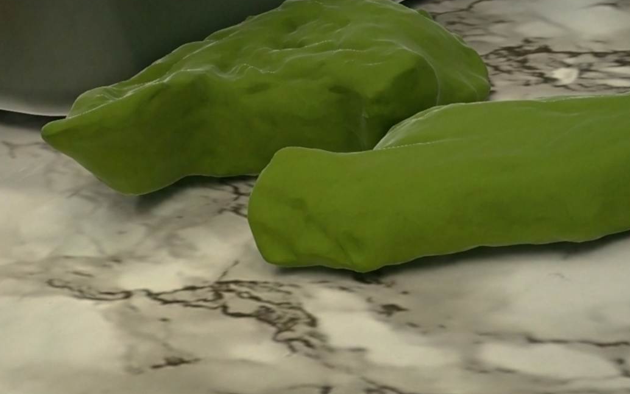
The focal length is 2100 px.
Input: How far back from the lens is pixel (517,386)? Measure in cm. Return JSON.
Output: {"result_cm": 31.1}
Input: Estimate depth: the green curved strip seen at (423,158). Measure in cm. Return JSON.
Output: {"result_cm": 35.4}
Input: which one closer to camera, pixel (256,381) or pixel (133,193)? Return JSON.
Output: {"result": "pixel (256,381)"}
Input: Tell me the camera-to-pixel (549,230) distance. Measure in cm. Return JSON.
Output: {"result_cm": 34.1}
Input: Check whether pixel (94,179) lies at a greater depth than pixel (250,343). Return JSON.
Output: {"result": true}
